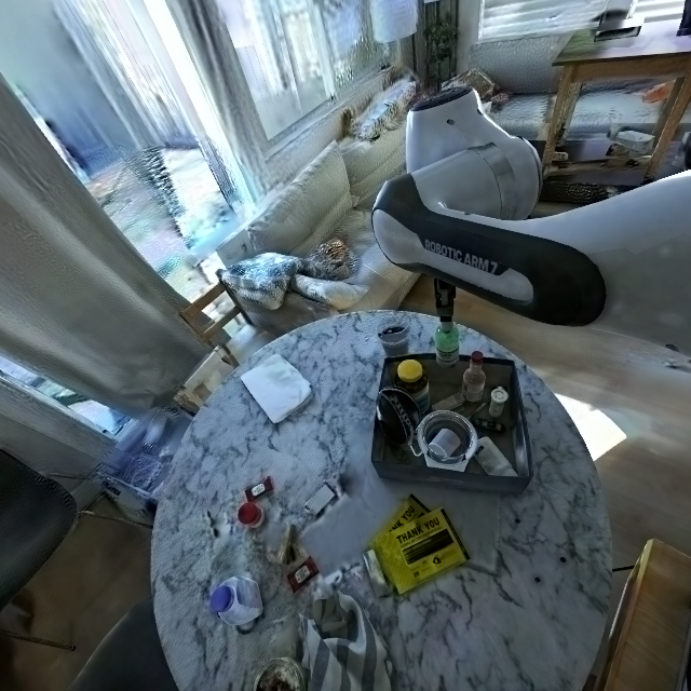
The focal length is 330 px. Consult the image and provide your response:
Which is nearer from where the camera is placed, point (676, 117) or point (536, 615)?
point (536, 615)

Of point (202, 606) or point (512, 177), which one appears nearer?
point (512, 177)

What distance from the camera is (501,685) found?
538 mm

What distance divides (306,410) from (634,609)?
2.506 ft

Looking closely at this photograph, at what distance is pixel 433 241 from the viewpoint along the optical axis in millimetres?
288

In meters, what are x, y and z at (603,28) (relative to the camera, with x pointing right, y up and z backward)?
(1.176, 1.447, -1.518)

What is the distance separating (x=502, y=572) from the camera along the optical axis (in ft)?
2.05

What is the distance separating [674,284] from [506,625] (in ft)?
2.20

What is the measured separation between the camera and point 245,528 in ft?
2.54

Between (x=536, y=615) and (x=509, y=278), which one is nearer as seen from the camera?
(x=509, y=278)

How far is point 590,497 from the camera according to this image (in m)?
0.67

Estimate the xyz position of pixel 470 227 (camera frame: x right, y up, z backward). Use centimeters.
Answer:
(9.5, 9.1, -25.5)

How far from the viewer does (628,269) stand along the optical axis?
0.601 feet

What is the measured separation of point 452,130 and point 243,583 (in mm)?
802

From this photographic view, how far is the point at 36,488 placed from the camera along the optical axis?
1336mm

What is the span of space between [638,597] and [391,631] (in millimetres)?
441

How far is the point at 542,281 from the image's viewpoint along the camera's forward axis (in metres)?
0.21
